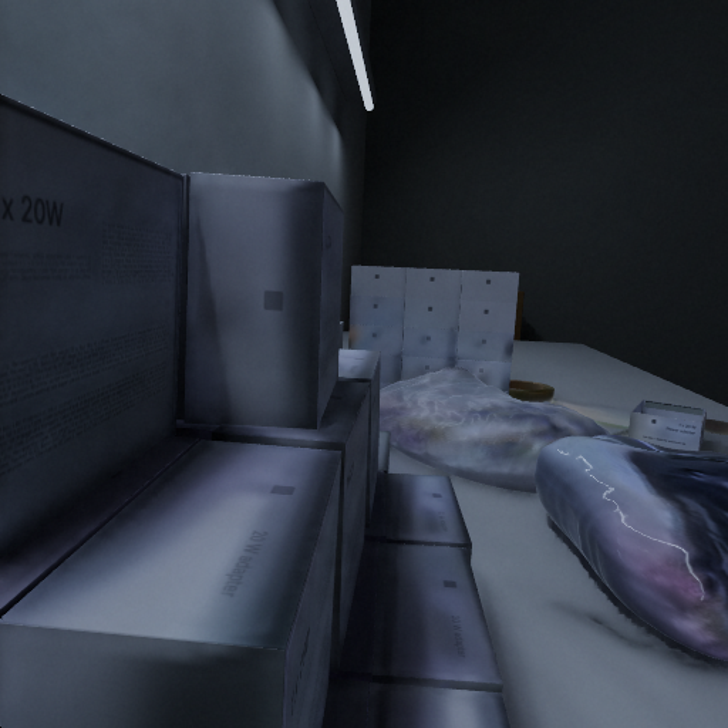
In this photo, of point column 63, row 587 and the stack box located at column 431, row 499, the one closer to the camera is point column 63, row 587.
The depth of point column 344, row 475 is 0.188 metres.
Judging by eye, point column 357, row 384 is 0.276 metres from the camera.
The range from the camera to point column 211, row 296 is 0.191 metres.
The depth of point column 496, row 279 is 0.846 metres.
